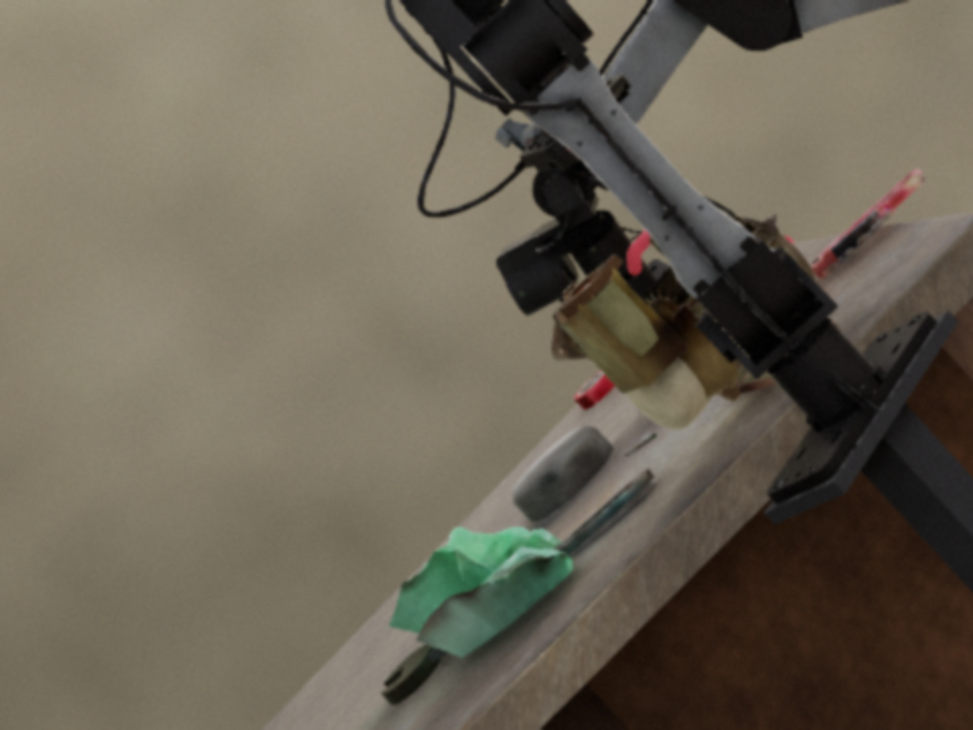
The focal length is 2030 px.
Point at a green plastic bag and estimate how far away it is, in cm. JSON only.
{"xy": [507, 578], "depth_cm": 181.7}
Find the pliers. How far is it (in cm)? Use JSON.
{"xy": [856, 238], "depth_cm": 196.5}
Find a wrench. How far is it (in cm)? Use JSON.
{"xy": [420, 658], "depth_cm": 193.9}
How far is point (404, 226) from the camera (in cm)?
330.2
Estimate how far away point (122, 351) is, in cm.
316.0
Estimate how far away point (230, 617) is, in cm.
315.3
